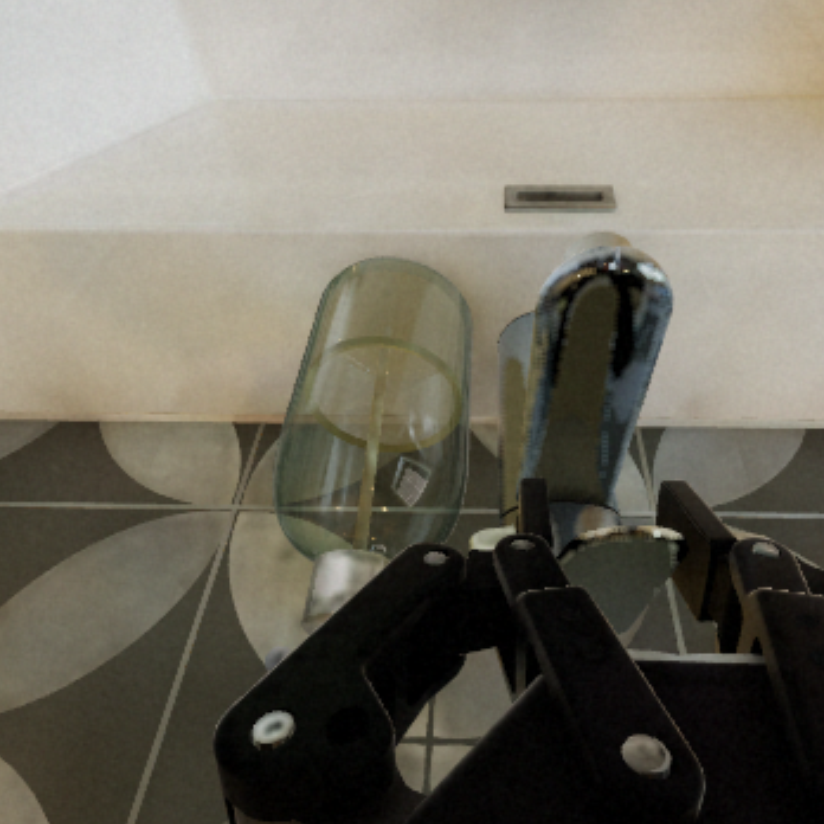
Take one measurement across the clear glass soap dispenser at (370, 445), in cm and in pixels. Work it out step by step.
Physical size ≈ 7.0 cm
Opposite edges: (277, 441), (468, 450)
Size in the image = √((468 − 277)² + (450 − 441)²) = 191 px
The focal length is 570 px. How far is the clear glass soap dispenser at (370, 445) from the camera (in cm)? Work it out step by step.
Distance from the camera = focal length × physical size / size in the image = 570 × 7.0 / 191 = 20.9 cm
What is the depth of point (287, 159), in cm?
28.3
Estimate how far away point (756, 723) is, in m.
0.079
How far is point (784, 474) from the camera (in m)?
0.317
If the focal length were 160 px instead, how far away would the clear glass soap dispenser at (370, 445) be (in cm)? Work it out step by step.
Distance from the camera = focal length × physical size / size in the image = 160 × 7.0 / 191 = 5.9 cm
